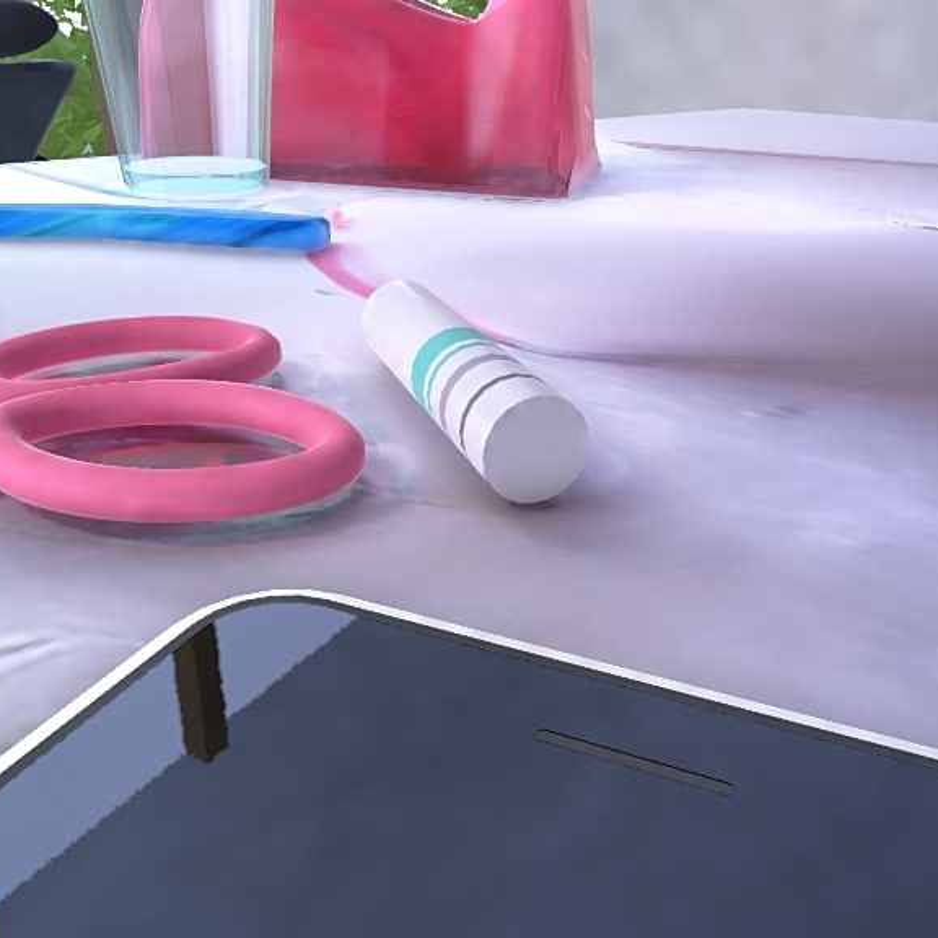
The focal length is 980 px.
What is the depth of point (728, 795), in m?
0.063
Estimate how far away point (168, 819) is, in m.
0.061
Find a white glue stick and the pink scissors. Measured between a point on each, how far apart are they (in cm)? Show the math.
White glue stick: pixel (463, 375), depth: about 13.7 cm
Pink scissors: pixel (17, 416), depth: about 13.6 cm
Gap across the image: about 6.2 cm
Depth gap = 13.7 - 13.6 = 0.1 cm
Distance = sqrt(gap across the image^2 + depth gap^2) = sqrt(6.2^2 + 0.1^2) = 6.2 cm
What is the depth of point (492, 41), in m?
0.365
